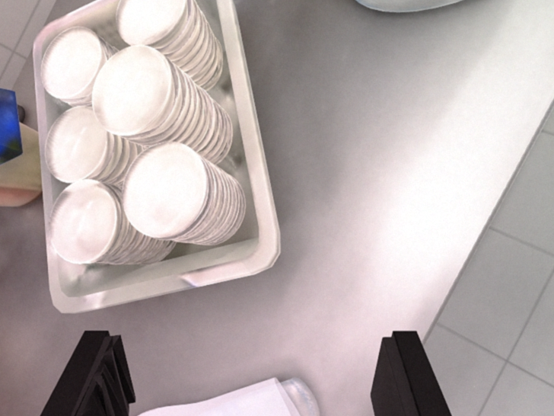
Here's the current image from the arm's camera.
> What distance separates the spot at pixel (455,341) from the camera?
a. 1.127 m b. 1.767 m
a
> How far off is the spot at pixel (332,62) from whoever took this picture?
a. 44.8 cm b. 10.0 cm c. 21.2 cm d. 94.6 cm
a
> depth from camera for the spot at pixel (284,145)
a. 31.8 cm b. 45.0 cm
b
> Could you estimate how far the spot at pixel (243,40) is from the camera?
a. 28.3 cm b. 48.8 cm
b
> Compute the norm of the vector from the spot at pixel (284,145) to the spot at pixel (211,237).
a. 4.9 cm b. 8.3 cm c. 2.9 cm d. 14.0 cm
d
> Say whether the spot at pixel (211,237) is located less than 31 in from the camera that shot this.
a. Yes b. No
a
